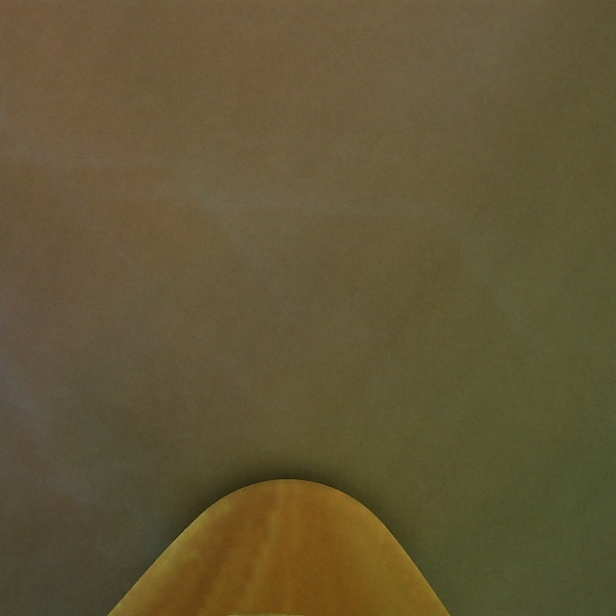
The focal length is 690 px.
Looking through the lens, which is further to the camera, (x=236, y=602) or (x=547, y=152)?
(x=547, y=152)

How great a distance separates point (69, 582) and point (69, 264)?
7.2 cm

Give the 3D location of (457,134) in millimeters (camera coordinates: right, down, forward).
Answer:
(32, -38, 150)

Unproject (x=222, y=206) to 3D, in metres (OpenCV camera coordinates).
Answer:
(-0.019, -0.022, 0.151)

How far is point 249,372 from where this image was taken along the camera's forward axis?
154 millimetres

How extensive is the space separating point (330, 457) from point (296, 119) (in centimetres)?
7.5

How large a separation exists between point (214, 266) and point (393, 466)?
0.060 meters

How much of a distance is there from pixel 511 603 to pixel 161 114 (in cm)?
13.4

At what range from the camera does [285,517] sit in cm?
11.5

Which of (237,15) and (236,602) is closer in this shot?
(236,602)

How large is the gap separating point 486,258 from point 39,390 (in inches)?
4.06

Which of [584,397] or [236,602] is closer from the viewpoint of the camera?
[236,602]

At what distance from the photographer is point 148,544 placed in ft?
0.513

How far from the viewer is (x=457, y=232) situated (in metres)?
0.151

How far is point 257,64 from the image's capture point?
0.149 metres

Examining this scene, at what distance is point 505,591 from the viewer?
0.157m

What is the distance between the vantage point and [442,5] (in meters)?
0.148

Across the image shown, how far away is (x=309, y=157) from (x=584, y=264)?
65mm

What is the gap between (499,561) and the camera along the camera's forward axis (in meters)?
0.157

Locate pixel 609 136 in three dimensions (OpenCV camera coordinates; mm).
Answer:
(65, -37, 150)

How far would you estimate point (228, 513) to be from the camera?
124 millimetres
